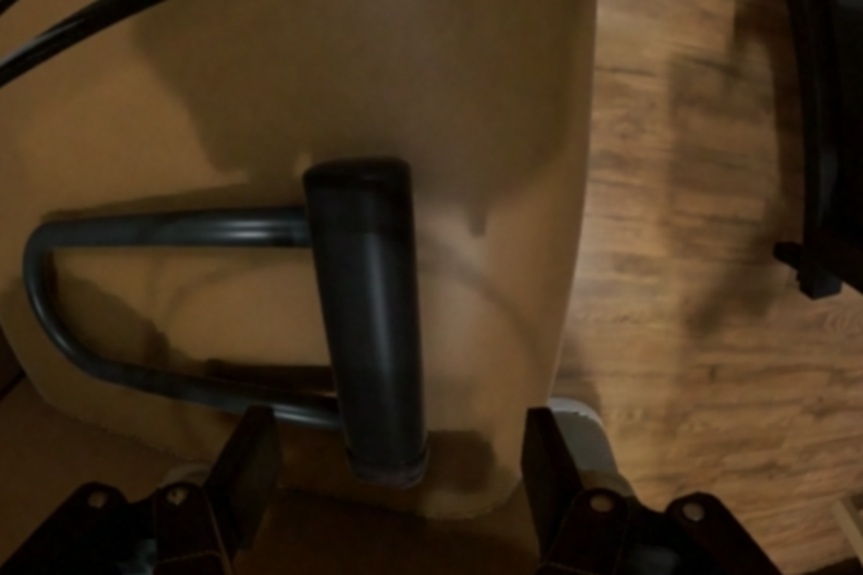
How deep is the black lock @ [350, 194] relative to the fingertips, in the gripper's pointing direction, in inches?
1.6 inches.
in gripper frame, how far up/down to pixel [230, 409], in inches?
2.0 inches down.
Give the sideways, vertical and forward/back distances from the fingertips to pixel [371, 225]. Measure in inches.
0.4 inches left, 2.0 inches up and 1.7 inches forward.
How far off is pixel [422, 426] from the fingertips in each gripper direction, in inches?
0.3 inches right, 1.8 inches down and 2.8 inches forward.
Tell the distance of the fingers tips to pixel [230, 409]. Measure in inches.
5.5 inches.
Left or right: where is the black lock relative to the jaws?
Left.
